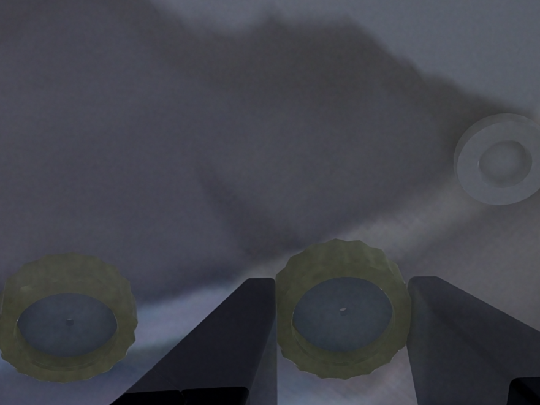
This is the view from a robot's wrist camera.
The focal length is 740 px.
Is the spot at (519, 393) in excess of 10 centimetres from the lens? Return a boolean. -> False
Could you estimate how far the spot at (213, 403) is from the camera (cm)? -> 6.7 centimetres
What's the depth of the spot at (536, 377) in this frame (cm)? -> 7.2 centimetres
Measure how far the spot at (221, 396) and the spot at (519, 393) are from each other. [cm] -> 2.8 centimetres
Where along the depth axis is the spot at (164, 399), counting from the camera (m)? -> 0.068 metres
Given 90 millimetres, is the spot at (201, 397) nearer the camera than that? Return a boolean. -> True
